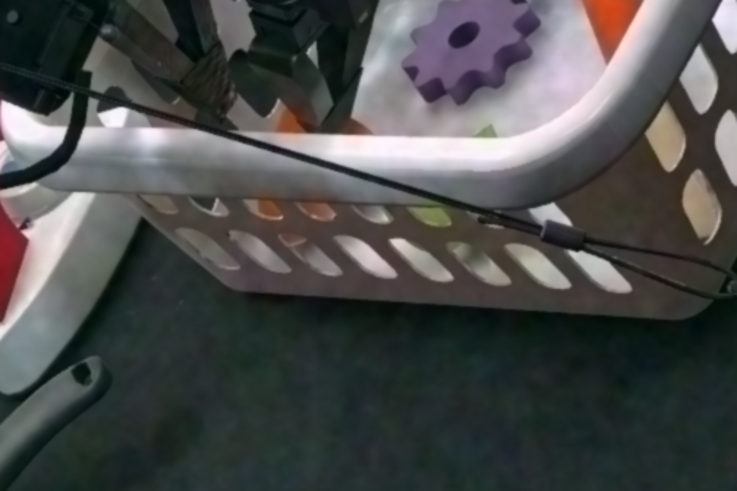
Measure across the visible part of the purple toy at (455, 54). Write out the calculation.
Real size ≈ 5.2 cm
Edges: (413, 85), (528, 3)
Apparent size = √((528 − 413)² + (85 − 3)²) = 141 px
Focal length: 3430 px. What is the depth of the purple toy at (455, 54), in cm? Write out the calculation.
Depth = focal length × real size / apparent size = 3430 × 5.2 / 141 = 126.5 cm
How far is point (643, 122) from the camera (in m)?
1.039
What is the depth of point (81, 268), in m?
1.284
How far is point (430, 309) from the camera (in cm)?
119.5
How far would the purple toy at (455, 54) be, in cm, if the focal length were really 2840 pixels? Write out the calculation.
Depth = focal length × real size / apparent size = 2840 × 5.2 / 141 = 104.7 cm
